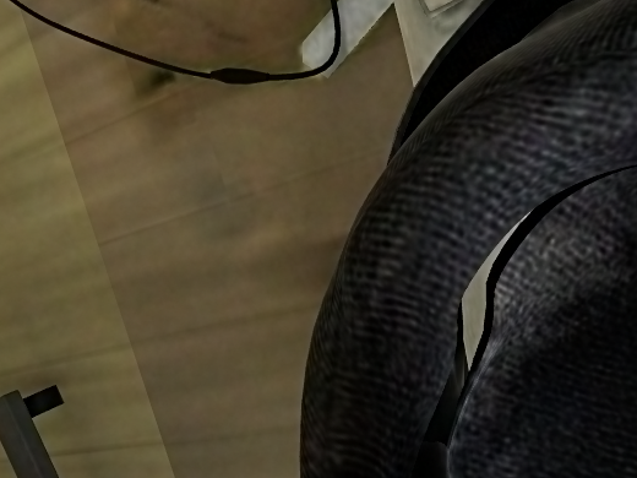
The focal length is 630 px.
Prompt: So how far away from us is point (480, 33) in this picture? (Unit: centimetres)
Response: 17.8 cm

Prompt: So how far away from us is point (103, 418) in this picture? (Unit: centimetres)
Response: 133.4 cm

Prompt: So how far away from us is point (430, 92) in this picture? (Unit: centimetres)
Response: 18.7 cm

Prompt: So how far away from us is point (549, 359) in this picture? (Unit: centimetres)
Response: 13.1 cm

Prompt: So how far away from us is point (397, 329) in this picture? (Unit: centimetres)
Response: 9.8 cm

